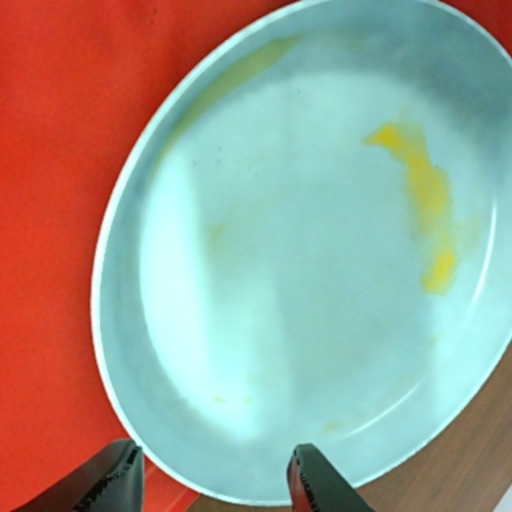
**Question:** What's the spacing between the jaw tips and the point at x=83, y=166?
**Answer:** 9 centimetres in a straight line.

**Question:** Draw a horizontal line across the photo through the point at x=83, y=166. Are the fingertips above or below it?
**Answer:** In the photo, the fingertips are below the point at x=83, y=166.

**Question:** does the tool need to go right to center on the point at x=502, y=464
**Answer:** yep

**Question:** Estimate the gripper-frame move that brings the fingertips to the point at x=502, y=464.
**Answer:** It's 20 centimetres right, 21 centimetres down and 25 centimetres forward in the gripper's frame.

